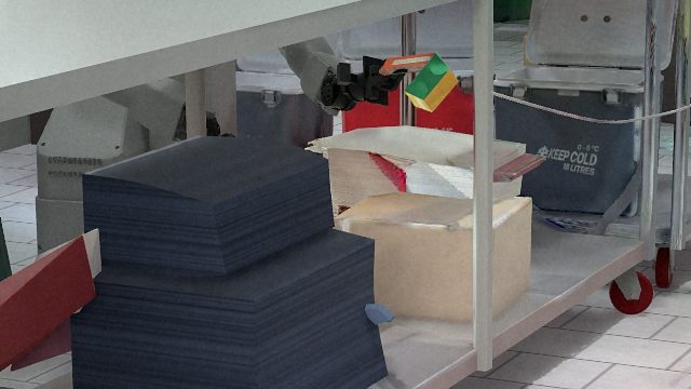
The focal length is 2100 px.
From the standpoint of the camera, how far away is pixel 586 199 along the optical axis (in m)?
4.905

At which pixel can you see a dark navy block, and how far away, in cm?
(204, 331), 334.3 cm

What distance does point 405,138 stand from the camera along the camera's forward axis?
4567 mm

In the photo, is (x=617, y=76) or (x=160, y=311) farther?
(x=617, y=76)

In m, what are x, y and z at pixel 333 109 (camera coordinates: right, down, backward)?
(-0.027, -0.186, -4.609)

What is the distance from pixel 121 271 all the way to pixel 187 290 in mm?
164

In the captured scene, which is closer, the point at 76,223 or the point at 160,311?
the point at 160,311

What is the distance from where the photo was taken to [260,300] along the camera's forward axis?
10.861 feet

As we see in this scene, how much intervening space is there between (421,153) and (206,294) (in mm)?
1186

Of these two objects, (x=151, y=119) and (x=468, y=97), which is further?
(x=468, y=97)

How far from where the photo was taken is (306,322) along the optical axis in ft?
11.381

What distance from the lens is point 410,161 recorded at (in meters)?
4.395

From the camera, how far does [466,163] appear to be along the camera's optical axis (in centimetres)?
436.0

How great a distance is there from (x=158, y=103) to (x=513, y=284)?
81.2cm

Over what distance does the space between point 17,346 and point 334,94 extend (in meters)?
1.500

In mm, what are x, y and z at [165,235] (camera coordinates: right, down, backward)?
(-292, 66, -3402)

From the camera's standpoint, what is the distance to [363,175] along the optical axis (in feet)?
14.611

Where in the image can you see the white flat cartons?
[360,149]

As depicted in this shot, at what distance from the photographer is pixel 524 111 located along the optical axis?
16.114 feet
